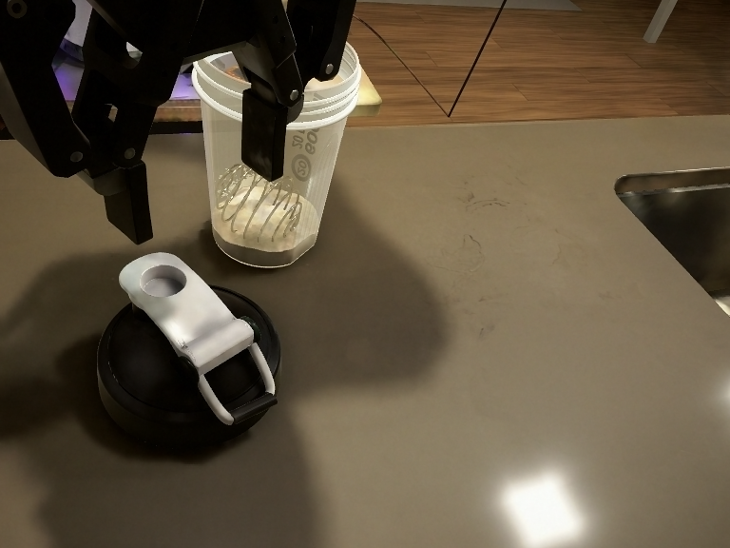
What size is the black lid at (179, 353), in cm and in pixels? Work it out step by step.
True span ~ 9.5 cm
Edges: (103, 331), (280, 384)
Span in the image = sqrt((280 - 103)**2 + (384 - 331)**2) = 185 px
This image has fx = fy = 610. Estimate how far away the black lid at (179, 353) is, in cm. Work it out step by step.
Distance = focal length * true span / span in the image = 610 * 9.5 / 185 = 31.3 cm
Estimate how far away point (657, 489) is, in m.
0.333
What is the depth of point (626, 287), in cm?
45.0
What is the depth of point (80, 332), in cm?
33.9
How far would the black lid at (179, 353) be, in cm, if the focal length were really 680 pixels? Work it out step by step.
Distance = focal length * true span / span in the image = 680 * 9.5 / 185 = 34.9 cm
